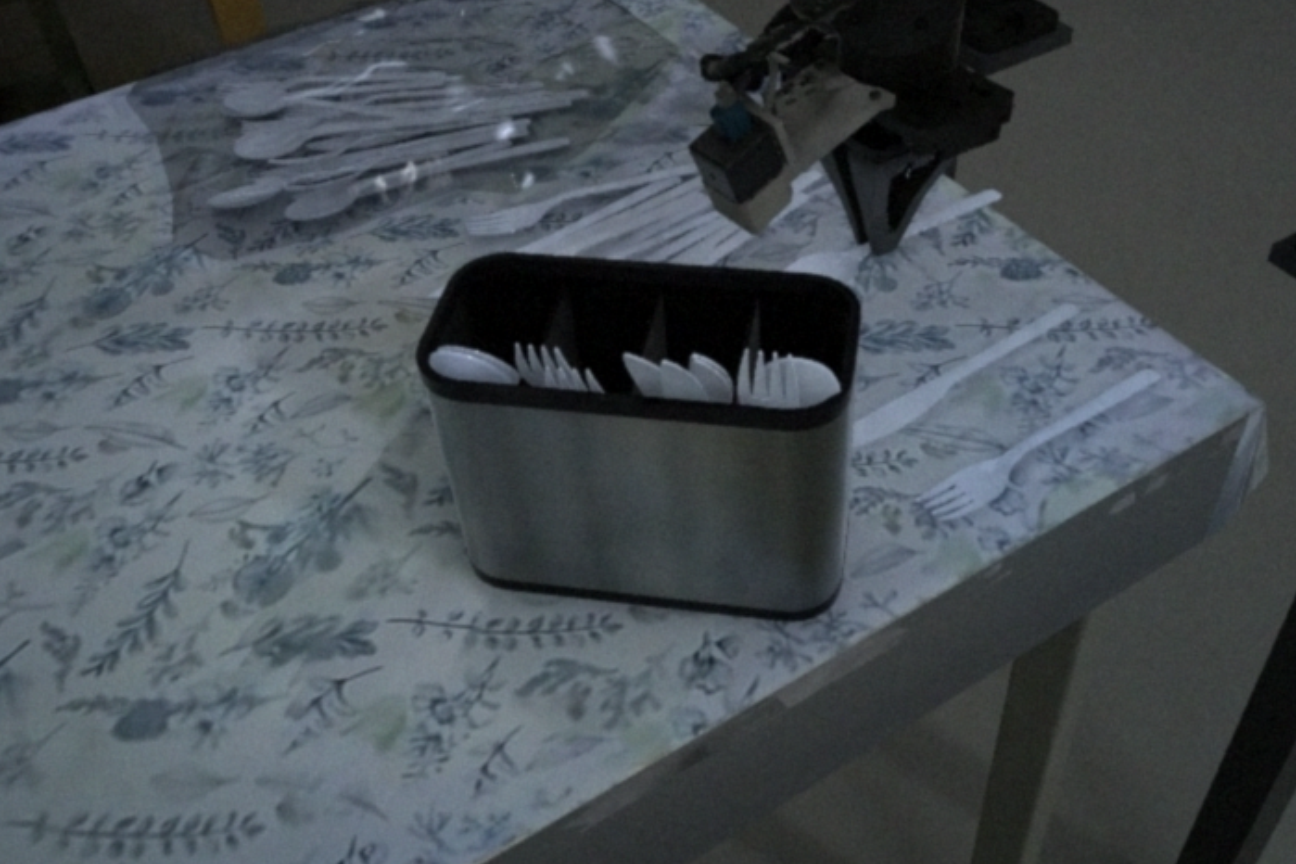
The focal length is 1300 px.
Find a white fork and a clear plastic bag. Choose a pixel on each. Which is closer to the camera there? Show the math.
White fork: pixel (520, 219), depth ≈ 80.9 cm
Clear plastic bag: pixel (440, 45), depth ≈ 91.6 cm
Depths: 80.9 < 91.6
Closer: white fork
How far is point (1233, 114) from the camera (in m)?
2.17
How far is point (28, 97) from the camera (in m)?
2.22
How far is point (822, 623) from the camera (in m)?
0.58
